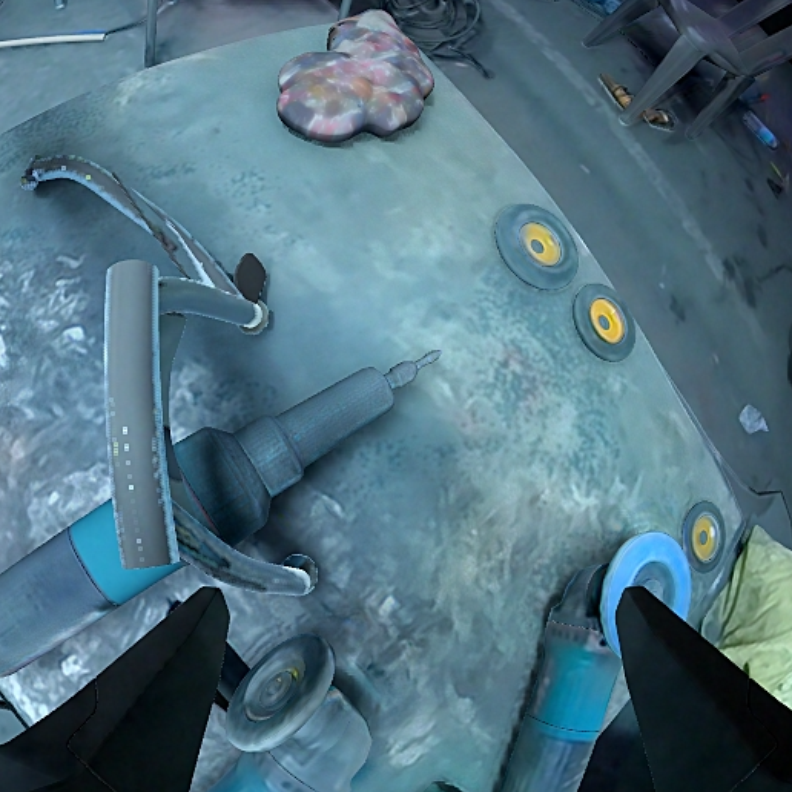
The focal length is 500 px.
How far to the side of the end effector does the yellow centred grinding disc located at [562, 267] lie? right by 13.7 centimetres
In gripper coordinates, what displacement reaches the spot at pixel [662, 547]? right by 17.9 centimetres, down by 15.4 centimetres, forward by 18.6 centimetres
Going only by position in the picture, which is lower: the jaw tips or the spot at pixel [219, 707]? the spot at pixel [219, 707]
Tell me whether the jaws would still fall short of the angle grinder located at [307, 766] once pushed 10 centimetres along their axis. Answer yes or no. no
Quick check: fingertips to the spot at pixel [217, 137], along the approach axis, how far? 35.8 centimetres
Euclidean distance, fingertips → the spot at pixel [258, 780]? 24.0 centimetres
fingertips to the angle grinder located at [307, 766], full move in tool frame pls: left by 6.8 centimetres, down by 21.0 centimetres, forward by 5.2 centimetres
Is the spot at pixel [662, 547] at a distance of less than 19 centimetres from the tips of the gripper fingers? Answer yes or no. no
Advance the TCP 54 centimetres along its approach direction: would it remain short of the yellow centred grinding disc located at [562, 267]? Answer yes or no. no
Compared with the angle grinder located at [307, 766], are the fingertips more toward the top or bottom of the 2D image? top
